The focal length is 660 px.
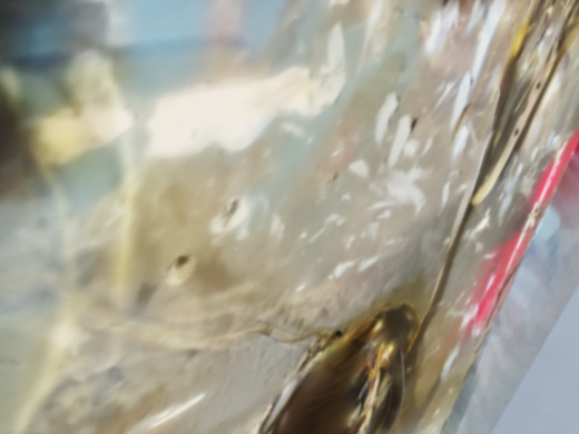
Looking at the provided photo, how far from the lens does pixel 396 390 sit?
0.928 meters

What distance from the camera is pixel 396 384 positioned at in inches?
36.20

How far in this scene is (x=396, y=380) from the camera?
913mm

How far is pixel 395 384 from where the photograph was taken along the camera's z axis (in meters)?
0.921

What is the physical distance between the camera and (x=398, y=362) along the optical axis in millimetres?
889

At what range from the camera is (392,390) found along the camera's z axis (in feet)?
3.073

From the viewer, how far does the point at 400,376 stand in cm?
90.9
